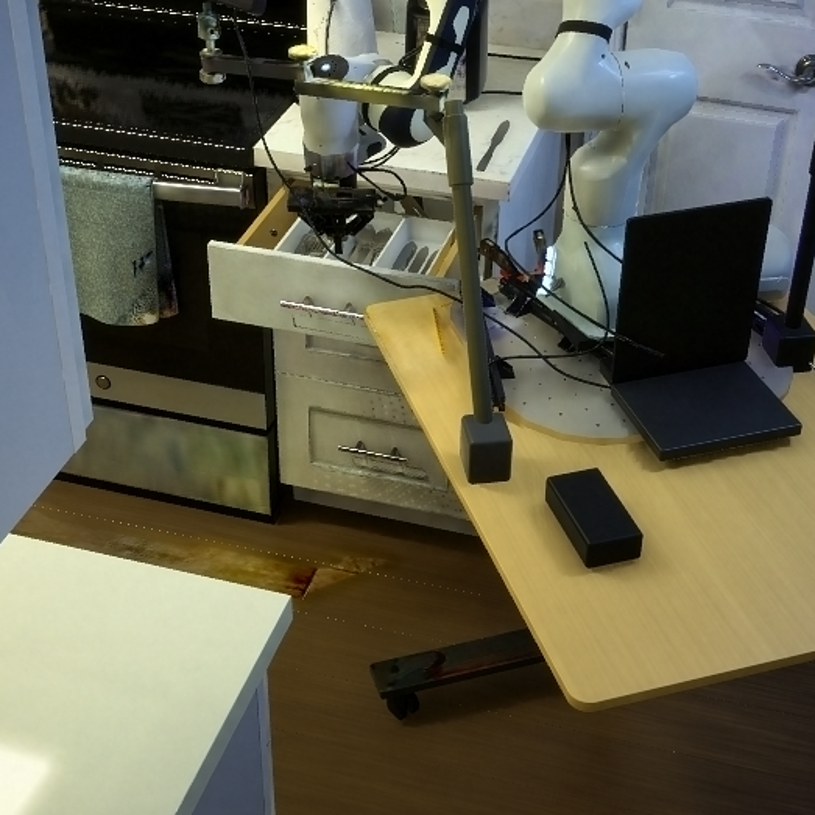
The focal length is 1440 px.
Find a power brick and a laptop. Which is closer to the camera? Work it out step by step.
Power brick: pixel (600, 510), depth ≈ 182.0 cm
Laptop: pixel (708, 295), depth ≈ 202.5 cm
Compare the depths: 182.0 < 202.5
Answer: power brick
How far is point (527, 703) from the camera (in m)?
2.736
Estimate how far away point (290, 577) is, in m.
3.028
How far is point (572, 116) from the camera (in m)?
2.030
